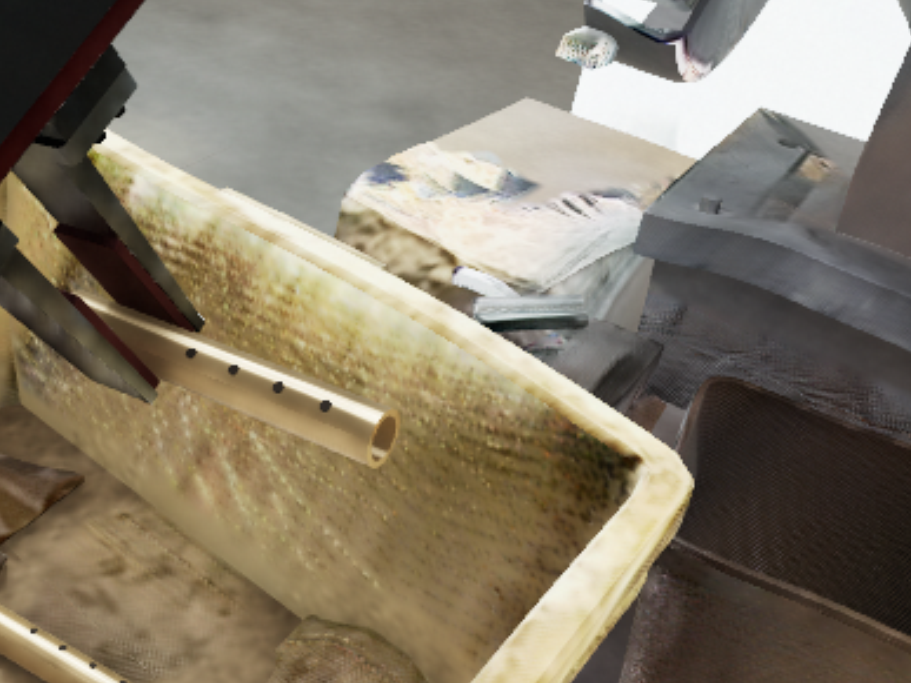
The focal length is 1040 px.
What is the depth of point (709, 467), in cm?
57.9
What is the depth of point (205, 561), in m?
0.45
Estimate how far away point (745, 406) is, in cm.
56.4
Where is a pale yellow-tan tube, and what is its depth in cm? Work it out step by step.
Location: (255, 382)
Endpoints: (219, 404), (241, 351)
Size in pixels = √((241 − 219)² + (404 − 351)²) = 57 px
Real size ≈ 1.5 cm
Depth = focal length × real size / size in pixels = 1040 × 1.5 / 57 = 27.4 cm
